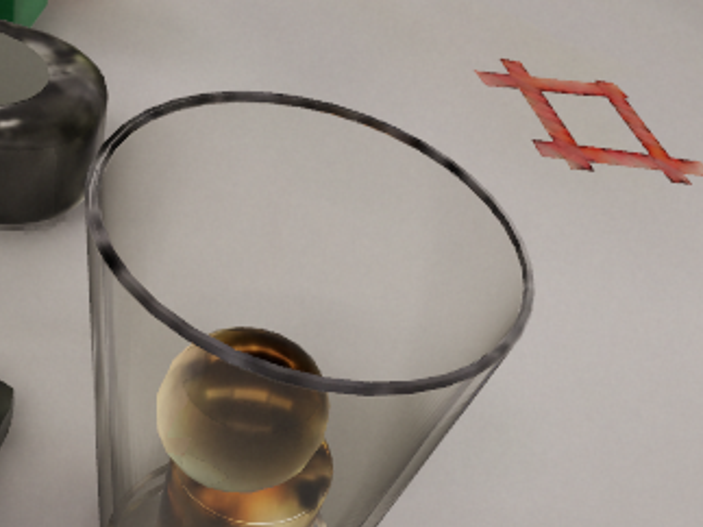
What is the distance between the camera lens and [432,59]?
1.605ft

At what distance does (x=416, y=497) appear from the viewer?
0.844 feet

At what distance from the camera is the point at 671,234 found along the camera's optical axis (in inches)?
16.56

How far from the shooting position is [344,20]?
49.3cm

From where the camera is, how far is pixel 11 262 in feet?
0.95

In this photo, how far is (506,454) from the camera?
28.0 cm

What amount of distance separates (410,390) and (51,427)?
0.505 feet

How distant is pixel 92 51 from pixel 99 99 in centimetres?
9.9

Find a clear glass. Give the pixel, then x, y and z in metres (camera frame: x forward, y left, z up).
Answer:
(236, 440), at (0.132, 0.017, -0.027)

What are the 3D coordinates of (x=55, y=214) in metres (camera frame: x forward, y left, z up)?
(0.302, 0.097, 0.016)

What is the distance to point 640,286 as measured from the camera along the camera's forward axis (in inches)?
14.86

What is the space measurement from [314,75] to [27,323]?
21.5 cm

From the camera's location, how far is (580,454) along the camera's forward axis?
0.29 m

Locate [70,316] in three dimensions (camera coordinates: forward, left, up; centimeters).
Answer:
(27.7, 8.6, -1.7)
